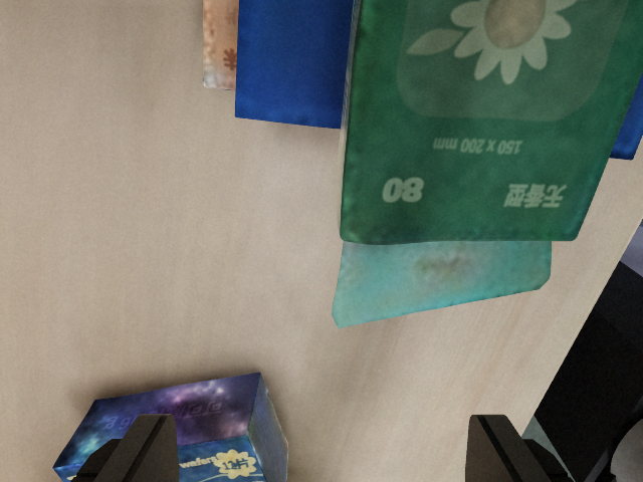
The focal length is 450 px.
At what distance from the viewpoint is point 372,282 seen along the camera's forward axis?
0.525 feet

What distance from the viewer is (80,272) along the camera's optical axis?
0.289 metres

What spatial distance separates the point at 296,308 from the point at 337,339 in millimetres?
39

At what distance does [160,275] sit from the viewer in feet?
0.963

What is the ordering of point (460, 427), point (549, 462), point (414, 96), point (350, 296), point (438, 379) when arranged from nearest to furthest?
point (549, 462)
point (414, 96)
point (350, 296)
point (438, 379)
point (460, 427)

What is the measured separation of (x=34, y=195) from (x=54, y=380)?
5.53 inches

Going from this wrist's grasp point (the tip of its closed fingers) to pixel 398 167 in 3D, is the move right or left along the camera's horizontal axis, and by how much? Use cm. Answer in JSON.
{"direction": "right", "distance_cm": 2.2}

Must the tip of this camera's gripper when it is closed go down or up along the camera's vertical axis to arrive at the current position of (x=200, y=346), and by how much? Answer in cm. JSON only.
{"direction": "down", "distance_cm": 2.6}

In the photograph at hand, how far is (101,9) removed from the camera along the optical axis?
0.228 meters

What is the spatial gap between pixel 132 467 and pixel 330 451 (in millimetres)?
319

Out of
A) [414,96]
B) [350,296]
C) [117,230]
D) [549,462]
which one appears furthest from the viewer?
[117,230]

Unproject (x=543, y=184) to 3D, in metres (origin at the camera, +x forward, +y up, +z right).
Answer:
(0.139, 0.017, 0.068)

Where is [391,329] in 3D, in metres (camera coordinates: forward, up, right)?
(0.323, -0.063, 0.050)

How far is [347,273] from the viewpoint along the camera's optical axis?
0.158 metres

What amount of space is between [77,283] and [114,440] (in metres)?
0.226

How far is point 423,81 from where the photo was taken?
0.123 metres

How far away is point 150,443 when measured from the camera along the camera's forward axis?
0.090 m

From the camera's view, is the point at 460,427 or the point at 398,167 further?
the point at 460,427

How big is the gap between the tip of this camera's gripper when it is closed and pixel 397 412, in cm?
27.3

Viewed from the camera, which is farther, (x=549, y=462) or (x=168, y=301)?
(x=168, y=301)

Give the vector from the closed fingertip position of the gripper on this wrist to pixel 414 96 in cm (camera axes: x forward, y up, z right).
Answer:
(1.9, 8.7, 2.5)

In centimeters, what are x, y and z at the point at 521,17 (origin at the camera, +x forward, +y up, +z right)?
(11.8, 5.8, 5.2)

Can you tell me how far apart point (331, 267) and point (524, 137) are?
0.181m

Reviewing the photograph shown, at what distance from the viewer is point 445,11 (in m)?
0.116

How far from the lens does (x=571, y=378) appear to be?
1.471 feet

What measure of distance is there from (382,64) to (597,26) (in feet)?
0.190

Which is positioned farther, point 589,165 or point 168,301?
point 168,301
